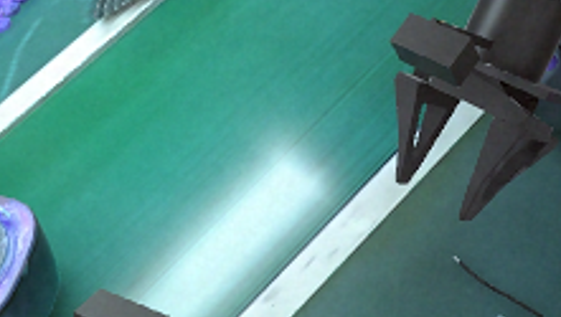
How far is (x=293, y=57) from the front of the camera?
1.088m

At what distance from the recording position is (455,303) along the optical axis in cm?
85.8

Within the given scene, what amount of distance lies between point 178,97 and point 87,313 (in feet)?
2.135

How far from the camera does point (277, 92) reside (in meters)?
1.059

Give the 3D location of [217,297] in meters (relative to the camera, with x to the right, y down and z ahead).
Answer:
(-0.063, 0.136, 0.914)

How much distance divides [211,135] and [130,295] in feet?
0.685

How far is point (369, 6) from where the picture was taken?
1.114 meters

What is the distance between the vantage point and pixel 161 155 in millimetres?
1035

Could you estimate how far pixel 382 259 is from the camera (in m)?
0.897

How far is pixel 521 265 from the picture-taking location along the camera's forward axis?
2.852ft

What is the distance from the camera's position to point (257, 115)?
3.427ft

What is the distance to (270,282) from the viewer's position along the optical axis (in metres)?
0.914

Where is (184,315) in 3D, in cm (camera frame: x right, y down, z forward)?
(-9.5, 15.3, 90.9)

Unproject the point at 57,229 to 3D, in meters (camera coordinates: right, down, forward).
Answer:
(-0.245, 0.079, 1.000)

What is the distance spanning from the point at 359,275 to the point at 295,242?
7.8cm
